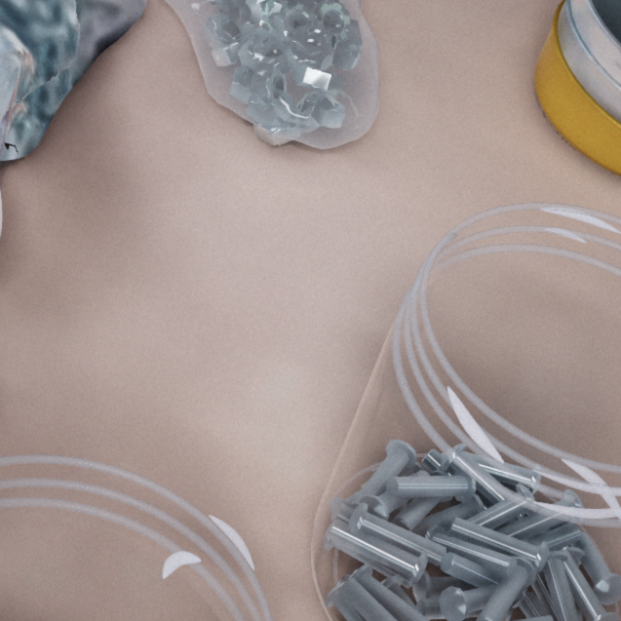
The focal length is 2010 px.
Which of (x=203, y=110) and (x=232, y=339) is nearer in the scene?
(x=232, y=339)

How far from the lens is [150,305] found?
543 millimetres

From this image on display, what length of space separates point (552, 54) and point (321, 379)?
156 mm

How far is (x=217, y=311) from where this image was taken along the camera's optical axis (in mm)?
548

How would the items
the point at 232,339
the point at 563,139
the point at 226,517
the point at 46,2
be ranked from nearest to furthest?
the point at 226,517, the point at 232,339, the point at 46,2, the point at 563,139

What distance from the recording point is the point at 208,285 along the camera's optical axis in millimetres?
554

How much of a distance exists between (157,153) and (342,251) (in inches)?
2.43

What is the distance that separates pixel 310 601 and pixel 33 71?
175 mm

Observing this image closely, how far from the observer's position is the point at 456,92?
0.64 m

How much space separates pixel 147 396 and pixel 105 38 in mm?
140

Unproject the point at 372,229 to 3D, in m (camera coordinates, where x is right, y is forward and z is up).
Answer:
(0.018, 0.586, 0.024)

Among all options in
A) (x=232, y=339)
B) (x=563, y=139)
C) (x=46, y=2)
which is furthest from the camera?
(x=563, y=139)

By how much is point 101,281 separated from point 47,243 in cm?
1.9

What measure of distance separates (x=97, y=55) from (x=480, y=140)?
0.12 meters

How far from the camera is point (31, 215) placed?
0.56 m

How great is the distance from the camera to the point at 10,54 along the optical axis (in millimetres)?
548

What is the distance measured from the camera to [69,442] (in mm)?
504

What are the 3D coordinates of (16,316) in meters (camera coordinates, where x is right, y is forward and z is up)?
(-0.078, 0.529, -0.002)

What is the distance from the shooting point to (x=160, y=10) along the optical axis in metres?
0.63

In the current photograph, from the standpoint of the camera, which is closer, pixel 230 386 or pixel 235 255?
pixel 230 386

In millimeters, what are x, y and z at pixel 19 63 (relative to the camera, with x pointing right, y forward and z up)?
(-80, 550, 68)

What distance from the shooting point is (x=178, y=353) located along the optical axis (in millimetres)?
534

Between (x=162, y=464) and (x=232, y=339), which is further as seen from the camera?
(x=232, y=339)
